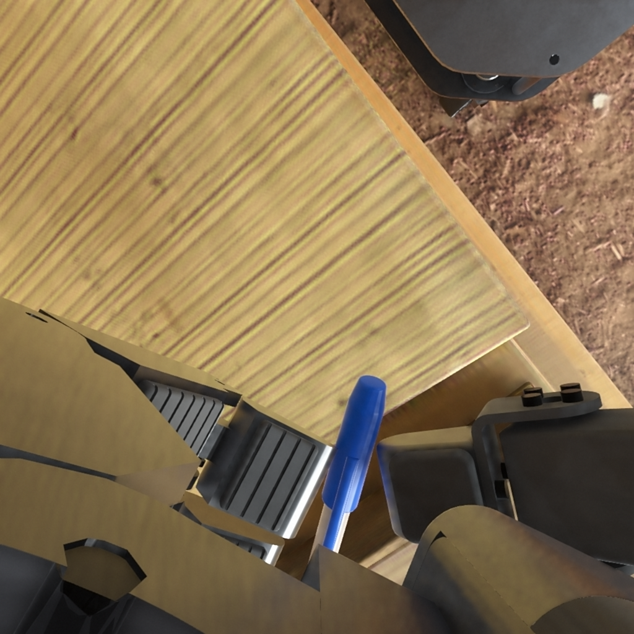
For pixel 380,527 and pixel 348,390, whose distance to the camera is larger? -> pixel 380,527
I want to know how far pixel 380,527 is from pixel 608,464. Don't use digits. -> one hundred seventeen millimetres
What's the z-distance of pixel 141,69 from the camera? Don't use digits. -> one hundred twenty-eight millimetres
